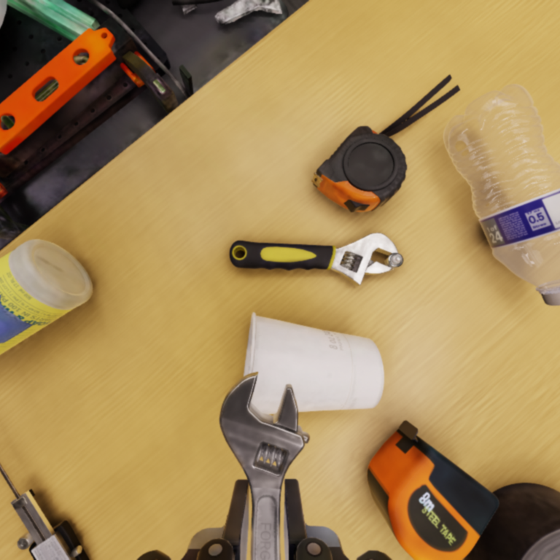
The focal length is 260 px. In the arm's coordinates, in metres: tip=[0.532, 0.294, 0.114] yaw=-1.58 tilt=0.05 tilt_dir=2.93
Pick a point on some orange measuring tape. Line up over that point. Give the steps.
Orange measuring tape: at (408, 502)
Spot straight below the gripper: (269, 399)
Error right in the picture ≈ 0.112 m
Error up in the picture ≈ -0.059 m
Picture right, in the arm's axes = (cos(yaw), sin(yaw)) = (cos(-1.58), sin(-1.58)) = (-0.009, -1.000)
Picture up, in the arm's axes = (-sin(yaw), cos(yaw)) = (1.000, -0.009)
Move = error right * picture right + error up * picture up = 0.112 * (-0.009, -1.000) + (-0.059) * (1.000, -0.009) = (-0.060, -0.111) m
New position = tip + move = (0.532, 0.294) + (-0.060, -0.111) = (0.472, 0.183) m
Length of the move = sqrt((-0.060)^2 + (-0.111)^2) = 0.126 m
Lined up before the move (within 0.02 m)? 0.126 >= 0.02, so no
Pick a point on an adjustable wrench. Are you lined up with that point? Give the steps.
Adjustable wrench: at (274, 259)
Spot straight below the gripper: (269, 399)
Error right in the picture ≈ 0.005 m
Error up in the picture ≈ 0.140 m
Picture right, in the arm's axes = (cos(yaw), sin(yaw)) = (cos(-1.58), sin(-1.58)) = (-0.009, -1.000)
Picture up, in the arm's axes = (-sin(yaw), cos(yaw)) = (1.000, -0.009)
Move = error right * picture right + error up * picture up = 0.005 * (-0.009, -1.000) + 0.140 * (1.000, -0.009) = (0.140, -0.006) m
New position = tip + move = (0.532, 0.294) + (0.140, -0.006) = (0.672, 0.288) m
Length of the move = sqrt(0.140^2 + (-0.006)^2) = 0.140 m
Lined up (within 0.02 m)? 0.140 >= 0.02, so no
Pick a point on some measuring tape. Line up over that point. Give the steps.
Measuring tape: at (381, 171)
Spot straight below the gripper: (269, 399)
Error right in the picture ≈ 0.103 m
Error up in the picture ≈ 0.219 m
Picture right, in the arm's axes = (cos(yaw), sin(yaw)) = (cos(-1.58), sin(-1.58)) = (-0.009, -1.000)
Picture up, in the arm's axes = (-sin(yaw), cos(yaw)) = (1.000, -0.009)
Move = error right * picture right + error up * picture up = 0.103 * (-0.009, -1.000) + 0.219 * (1.000, -0.009) = (0.218, -0.105) m
New position = tip + move = (0.532, 0.294) + (0.218, -0.105) = (0.750, 0.189) m
Length of the move = sqrt(0.218^2 + (-0.105)^2) = 0.242 m
Lined up before the move (within 0.02 m)? 0.242 >= 0.02, so no
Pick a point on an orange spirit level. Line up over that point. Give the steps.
Orange spirit level: at (98, 47)
Spot straight below the gripper: (269, 399)
Error right in the picture ≈ -0.191 m
Error up in the picture ≈ 0.379 m
Picture right, in the arm's axes = (cos(yaw), sin(yaw)) = (cos(-1.58), sin(-1.58)) = (-0.009, -1.000)
Picture up, in the arm's axes = (-sin(yaw), cos(yaw)) = (1.000, -0.009)
Move = error right * picture right + error up * picture up = -0.191 * (-0.009, -1.000) + 0.379 * (1.000, -0.009) = (0.381, 0.188) m
New position = tip + move = (0.532, 0.294) + (0.381, 0.188) = (0.913, 0.482) m
Length of the move = sqrt(0.381^2 + 0.188^2) = 0.425 m
Lined up before the move (within 0.02 m)? 0.425 >= 0.02, so no
